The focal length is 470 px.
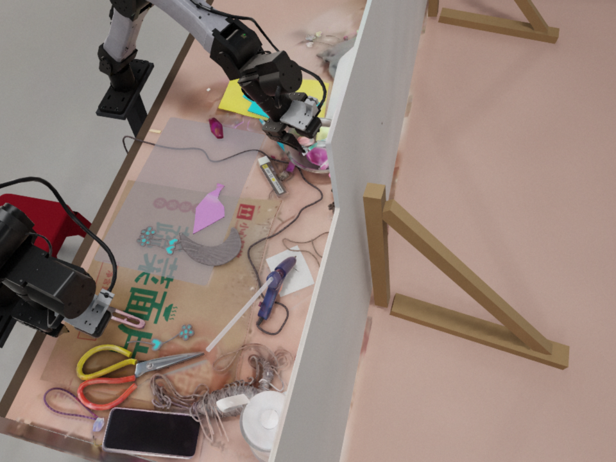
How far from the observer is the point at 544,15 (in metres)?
1.420

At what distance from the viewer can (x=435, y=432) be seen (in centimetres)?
83.4

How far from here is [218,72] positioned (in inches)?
50.41

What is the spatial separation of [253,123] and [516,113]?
2.161 ft

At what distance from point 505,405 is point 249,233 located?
1.923 feet

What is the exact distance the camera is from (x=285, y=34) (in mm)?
1363

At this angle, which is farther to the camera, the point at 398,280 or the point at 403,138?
the point at 403,138

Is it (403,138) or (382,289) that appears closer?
(382,289)

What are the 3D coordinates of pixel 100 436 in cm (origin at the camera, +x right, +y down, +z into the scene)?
(-36.8, 36.5, 80.7)

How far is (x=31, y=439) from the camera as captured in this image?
2.621 feet

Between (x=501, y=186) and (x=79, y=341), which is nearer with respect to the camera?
(x=79, y=341)

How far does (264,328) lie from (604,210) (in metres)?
0.784

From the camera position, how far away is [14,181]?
0.556 meters

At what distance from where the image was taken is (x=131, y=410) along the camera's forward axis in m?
0.820

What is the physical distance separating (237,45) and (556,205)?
0.769m

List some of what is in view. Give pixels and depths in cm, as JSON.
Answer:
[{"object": "grey crescent moon", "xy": [207, 255], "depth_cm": 98.1}, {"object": "translucent plastic sheet", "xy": [180, 180], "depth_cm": 108.6}, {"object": "scissors", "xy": [182, 357], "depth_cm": 86.8}, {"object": "black phone", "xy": [181, 442], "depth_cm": 79.8}]

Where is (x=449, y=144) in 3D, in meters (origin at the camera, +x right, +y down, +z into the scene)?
(0.340, -0.209, 1.165)

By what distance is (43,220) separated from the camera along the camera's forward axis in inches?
56.97
